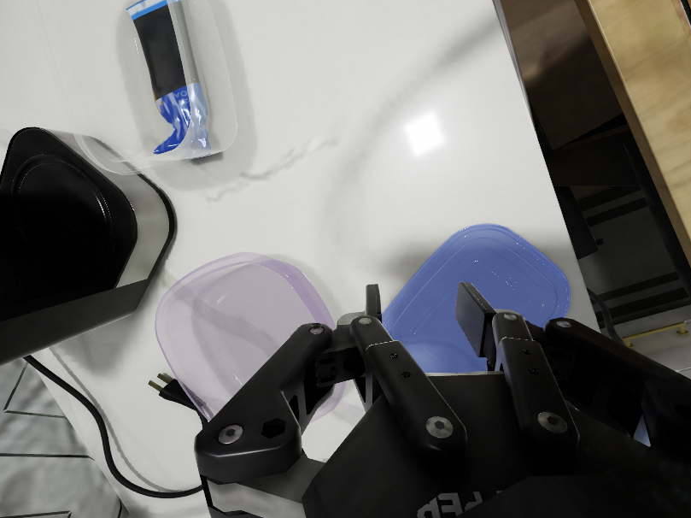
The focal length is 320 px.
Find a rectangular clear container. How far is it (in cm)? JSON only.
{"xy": [110, 126], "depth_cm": 25.1}
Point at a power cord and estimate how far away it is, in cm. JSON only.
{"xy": [70, 391], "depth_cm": 38.4}
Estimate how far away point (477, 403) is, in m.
0.09
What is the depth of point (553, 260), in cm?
25.4
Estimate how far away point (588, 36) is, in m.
0.94
